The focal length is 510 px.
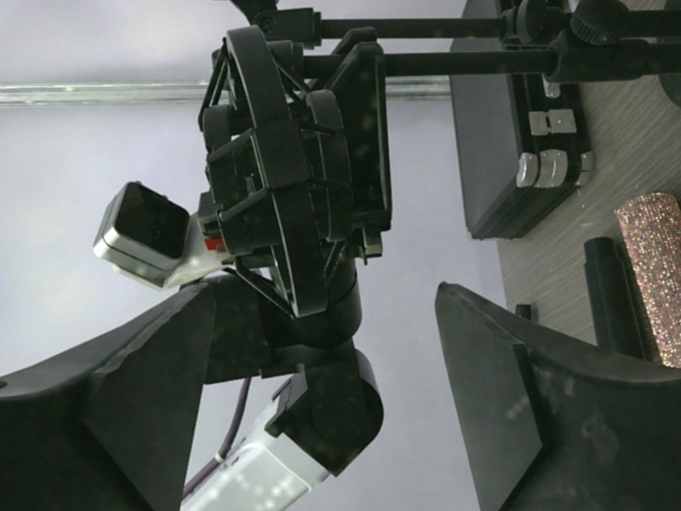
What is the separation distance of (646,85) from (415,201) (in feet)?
1.600

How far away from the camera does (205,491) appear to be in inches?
14.13

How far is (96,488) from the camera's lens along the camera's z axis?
0.268ft

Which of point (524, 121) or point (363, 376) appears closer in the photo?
point (363, 376)

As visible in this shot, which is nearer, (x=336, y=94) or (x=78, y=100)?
(x=336, y=94)

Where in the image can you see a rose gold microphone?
(661,278)

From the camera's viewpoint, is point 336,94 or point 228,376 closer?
point 336,94

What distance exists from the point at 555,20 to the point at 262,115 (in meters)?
0.258

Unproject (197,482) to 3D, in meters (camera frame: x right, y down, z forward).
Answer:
(-0.105, 0.166, 0.369)

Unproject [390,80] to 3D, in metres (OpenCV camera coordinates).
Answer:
(0.091, -0.321, 0.945)

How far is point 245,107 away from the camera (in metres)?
0.218

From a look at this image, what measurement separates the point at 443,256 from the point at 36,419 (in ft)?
2.691

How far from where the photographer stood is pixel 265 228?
0.527 ft

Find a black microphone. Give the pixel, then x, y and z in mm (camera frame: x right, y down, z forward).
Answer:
(616, 309), at (227, 44, 428)

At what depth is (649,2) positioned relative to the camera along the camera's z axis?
0.415 meters

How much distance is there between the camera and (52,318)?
0.795 meters

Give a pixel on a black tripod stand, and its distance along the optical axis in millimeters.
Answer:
(287, 208), 133 millimeters

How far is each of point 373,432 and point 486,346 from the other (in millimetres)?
256

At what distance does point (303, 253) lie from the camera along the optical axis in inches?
5.40

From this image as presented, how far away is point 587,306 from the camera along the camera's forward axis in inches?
20.39
